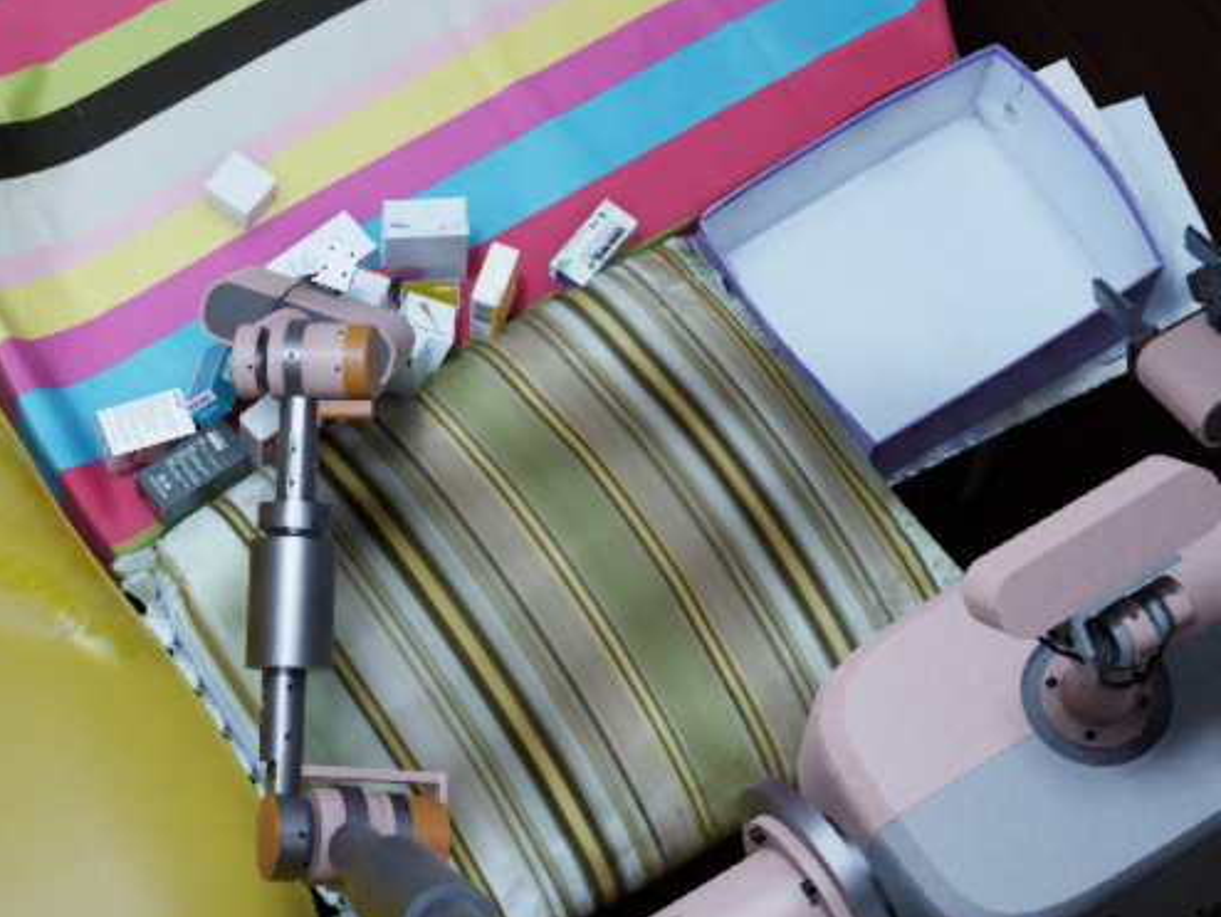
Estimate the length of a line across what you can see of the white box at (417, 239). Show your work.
Real size ≈ 6.9 cm
Edge pixels: (380, 239), (468, 239)
Apparent size = 468 - 380 = 88 px
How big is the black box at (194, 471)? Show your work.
Real size ≈ 8.8 cm
Edge pixels: (145, 504), (241, 441)
Apparent size = √((241 - 145)² + (504 - 441)²) = 115 px
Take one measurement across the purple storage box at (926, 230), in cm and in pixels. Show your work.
Real size ≈ 26.5 cm
Edge pixels: (855, 114), (1028, 395)
Apparent size = √((1028 - 855)² + (395 - 114)²) = 330 px
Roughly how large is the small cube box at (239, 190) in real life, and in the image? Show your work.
Real size ≈ 5.1 cm
Edge pixels: (214, 173), (267, 210)
Apparent size = √((267 - 214)² + (210 - 173)²) = 65 px
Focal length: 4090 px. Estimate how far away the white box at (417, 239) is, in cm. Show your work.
Distance from the camera = focal length · real size / apparent size = 4090 · 6.9 / 88 = 320.7 cm
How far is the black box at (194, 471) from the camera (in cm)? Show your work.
Distance from the camera = focal length · real size / apparent size = 4090 · 8.8 / 115 = 313.0 cm
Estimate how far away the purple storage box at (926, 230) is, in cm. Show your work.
Distance from the camera = focal length · real size / apparent size = 4090 · 26.5 / 330 = 328.4 cm
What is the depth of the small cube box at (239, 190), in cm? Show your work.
Distance from the camera = focal length · real size / apparent size = 4090 · 5.1 / 65 = 320.9 cm
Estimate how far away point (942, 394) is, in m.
3.303
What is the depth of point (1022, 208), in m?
3.371
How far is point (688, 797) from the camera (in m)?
3.018
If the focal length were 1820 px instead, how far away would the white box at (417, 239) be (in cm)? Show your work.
Distance from the camera = focal length · real size / apparent size = 1820 · 6.9 / 88 = 142.7 cm
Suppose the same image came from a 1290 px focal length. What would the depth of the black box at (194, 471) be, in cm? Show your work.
Distance from the camera = focal length · real size / apparent size = 1290 · 8.8 / 115 = 98.7 cm
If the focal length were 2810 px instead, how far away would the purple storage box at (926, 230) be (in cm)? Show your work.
Distance from the camera = focal length · real size / apparent size = 2810 · 26.5 / 330 = 225.7 cm
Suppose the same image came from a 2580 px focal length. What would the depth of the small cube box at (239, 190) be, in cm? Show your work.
Distance from the camera = focal length · real size / apparent size = 2580 · 5.1 / 65 = 202.4 cm
